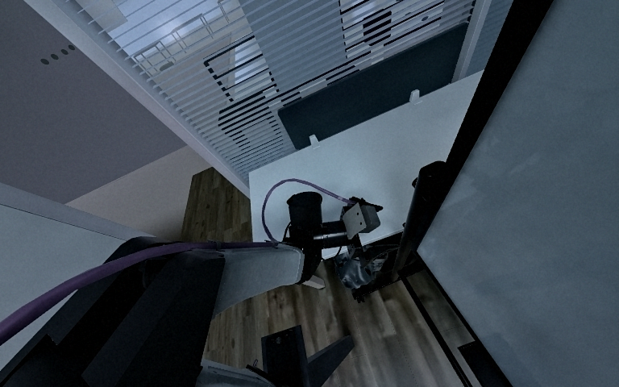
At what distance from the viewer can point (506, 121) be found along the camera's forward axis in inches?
6.16

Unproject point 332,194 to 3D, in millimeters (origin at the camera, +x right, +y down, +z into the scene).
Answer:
(42, 2, 336)

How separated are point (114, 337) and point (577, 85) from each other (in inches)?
12.13

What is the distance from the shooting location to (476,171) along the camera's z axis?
207 millimetres

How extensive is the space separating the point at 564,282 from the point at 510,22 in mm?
228

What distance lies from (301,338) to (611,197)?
1.633ft

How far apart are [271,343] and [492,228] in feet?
1.521

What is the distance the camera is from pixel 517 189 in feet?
0.566

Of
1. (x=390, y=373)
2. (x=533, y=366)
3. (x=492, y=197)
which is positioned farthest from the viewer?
(x=390, y=373)

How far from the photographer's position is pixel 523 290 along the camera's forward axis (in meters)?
0.219

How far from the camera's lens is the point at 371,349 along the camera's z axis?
1049 mm

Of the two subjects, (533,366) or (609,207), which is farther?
(533,366)

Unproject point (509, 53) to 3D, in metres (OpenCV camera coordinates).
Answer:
(0.144, -0.100, 0.131)

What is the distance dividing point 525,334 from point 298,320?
1.256 metres

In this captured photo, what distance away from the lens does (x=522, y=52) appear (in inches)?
4.98

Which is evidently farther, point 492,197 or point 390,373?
point 390,373

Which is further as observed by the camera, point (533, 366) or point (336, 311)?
point (336, 311)

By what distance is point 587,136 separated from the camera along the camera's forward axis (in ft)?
0.383

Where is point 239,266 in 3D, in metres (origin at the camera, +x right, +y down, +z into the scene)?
(-0.067, 0.070, 0.175)

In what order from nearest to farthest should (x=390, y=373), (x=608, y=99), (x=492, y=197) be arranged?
(x=608, y=99) < (x=492, y=197) < (x=390, y=373)

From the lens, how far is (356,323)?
113.4cm

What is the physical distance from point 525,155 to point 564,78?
60mm

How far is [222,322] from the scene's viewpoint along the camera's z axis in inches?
54.80
